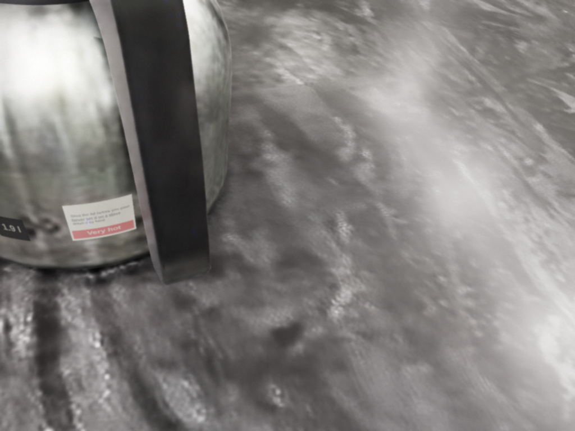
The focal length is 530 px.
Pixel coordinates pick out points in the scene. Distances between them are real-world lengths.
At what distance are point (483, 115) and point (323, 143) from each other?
0.136 meters

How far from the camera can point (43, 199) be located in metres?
0.225

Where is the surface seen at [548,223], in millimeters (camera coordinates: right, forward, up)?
(161, 330, -5)

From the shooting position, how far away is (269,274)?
280mm

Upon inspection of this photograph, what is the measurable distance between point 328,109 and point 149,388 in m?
0.238

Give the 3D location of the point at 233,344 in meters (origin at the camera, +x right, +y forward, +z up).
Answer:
(-0.025, 0.250, -0.060)

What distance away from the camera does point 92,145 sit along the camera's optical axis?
8.36 inches

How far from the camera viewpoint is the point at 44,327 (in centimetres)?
24.6

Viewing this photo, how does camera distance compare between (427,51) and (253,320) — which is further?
(427,51)

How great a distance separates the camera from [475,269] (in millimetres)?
298

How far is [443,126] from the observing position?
0.391m

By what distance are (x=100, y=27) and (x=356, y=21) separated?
376 millimetres

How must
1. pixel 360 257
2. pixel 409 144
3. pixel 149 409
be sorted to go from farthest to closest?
1. pixel 409 144
2. pixel 360 257
3. pixel 149 409

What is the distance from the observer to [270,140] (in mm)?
359

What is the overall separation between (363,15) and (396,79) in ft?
0.360

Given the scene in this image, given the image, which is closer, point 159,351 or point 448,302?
point 159,351

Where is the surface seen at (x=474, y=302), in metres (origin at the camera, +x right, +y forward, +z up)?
(0.098, 0.281, -0.046)

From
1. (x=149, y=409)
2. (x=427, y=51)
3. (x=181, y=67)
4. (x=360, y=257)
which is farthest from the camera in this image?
(x=427, y=51)

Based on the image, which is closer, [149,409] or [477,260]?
[149,409]

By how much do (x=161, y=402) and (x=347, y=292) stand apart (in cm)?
10.6

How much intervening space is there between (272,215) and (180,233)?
118mm

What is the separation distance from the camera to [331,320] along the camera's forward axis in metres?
0.264

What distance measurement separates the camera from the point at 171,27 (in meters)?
0.151
